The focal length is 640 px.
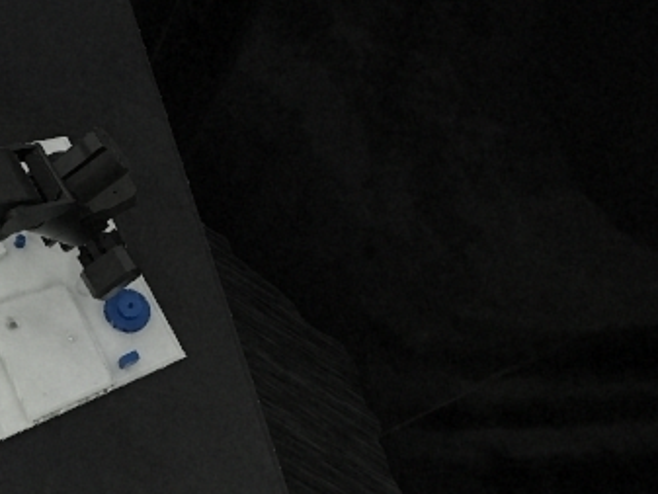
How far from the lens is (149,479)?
0.736 m

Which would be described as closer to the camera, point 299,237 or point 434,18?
point 434,18

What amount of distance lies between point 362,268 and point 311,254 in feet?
0.549

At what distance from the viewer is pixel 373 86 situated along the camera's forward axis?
1.422 metres

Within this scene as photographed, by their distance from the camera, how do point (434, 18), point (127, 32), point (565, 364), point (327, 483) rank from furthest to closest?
point (327, 483) → point (565, 364) → point (434, 18) → point (127, 32)

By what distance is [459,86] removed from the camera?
53.28 inches

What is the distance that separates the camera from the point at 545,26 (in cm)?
122.6

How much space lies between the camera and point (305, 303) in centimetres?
191.2

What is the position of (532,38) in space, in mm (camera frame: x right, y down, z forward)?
(363, -387, 1247)

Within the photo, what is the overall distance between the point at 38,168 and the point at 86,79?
19.05 inches

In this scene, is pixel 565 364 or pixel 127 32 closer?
pixel 127 32

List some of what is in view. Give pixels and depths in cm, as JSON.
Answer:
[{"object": "blue gear", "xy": [120, 307], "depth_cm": 79.8}]

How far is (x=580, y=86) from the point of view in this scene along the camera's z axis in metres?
1.242

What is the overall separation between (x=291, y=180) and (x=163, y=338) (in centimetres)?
89.8

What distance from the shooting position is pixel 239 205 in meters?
1.836

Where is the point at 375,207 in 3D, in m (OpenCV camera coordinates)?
(0.106, -0.098, 1.613)

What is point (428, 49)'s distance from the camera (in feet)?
4.291

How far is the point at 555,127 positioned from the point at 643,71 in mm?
170
